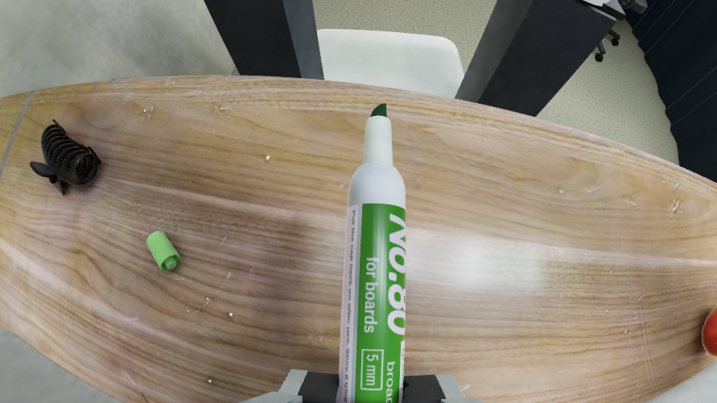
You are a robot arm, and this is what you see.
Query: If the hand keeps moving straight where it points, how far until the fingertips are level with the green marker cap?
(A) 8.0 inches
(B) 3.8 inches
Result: B
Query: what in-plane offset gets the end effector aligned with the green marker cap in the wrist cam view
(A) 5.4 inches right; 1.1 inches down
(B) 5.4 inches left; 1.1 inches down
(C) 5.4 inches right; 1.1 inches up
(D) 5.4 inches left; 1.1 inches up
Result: D
